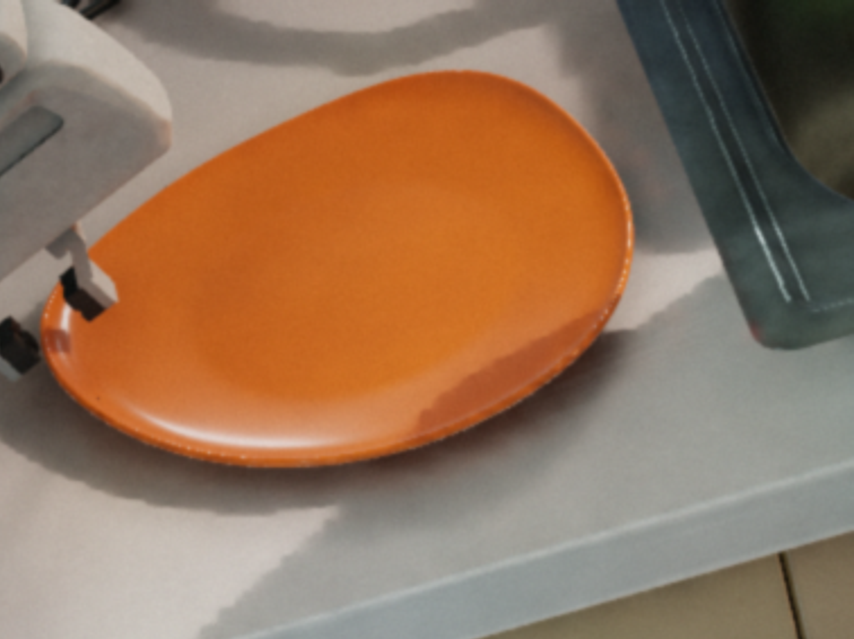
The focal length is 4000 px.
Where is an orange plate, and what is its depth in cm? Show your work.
Pixel: (324, 226)
Opposite edges: (94, 415), (607, 159)
Apparent span = √((607 − 94)² + (415 − 159)²) = 573 px
Physical span ≈ 23.6 cm
Depth = focal length × physical span ÷ apparent span = 4000 × 23.6 ÷ 573 = 164.7 cm
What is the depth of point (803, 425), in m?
1.486
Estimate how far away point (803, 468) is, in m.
1.468
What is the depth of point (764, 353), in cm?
152.4
